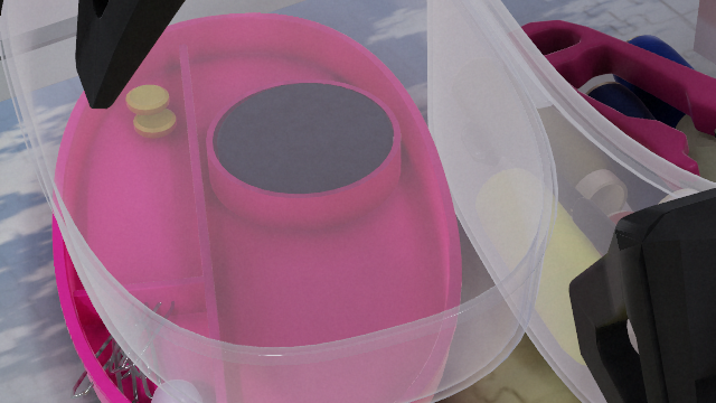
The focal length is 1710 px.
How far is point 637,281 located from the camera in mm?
219

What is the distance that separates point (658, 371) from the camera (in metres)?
0.220

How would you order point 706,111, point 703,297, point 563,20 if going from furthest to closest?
point 563,20
point 706,111
point 703,297

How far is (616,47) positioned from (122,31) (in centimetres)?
13.9

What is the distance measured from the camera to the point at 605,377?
0.282 metres

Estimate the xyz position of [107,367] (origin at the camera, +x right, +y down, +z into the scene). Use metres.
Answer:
(-0.047, 0.031, 0.323)

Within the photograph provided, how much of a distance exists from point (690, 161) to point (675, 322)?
0.122 meters

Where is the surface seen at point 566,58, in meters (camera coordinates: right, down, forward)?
(0.045, -0.031, 0.372)

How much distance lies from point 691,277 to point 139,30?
10.0 centimetres

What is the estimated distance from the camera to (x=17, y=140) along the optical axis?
15.28 inches

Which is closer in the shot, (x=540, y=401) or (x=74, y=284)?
(x=540, y=401)

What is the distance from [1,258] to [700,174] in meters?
0.144

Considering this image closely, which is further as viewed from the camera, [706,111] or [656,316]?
[706,111]

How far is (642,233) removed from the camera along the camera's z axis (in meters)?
0.217

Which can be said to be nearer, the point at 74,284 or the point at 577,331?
the point at 577,331

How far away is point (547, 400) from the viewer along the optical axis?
32.2 centimetres

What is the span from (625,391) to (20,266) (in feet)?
0.459

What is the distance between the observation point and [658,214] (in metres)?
0.218

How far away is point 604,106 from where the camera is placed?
354 millimetres

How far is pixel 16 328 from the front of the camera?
1.118 ft

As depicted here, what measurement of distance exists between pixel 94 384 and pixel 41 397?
0.50 inches

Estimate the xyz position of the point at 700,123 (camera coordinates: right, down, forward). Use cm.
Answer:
(7.0, -1.6, 34.9)

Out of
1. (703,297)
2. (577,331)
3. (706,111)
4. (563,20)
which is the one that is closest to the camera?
(703,297)
